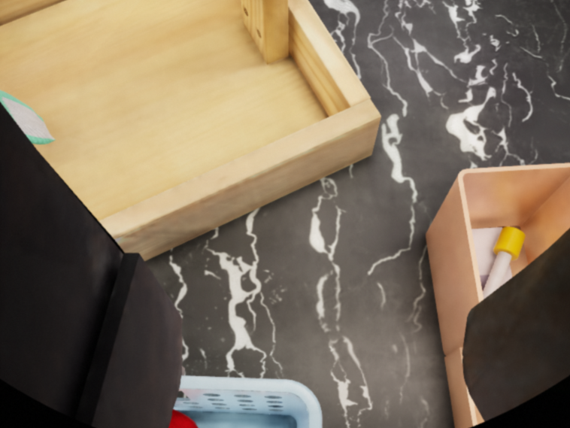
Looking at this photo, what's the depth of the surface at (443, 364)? 365 mm.
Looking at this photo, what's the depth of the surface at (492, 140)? 420 mm.
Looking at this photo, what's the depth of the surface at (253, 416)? 354 mm.
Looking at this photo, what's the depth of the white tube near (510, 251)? 355 mm.
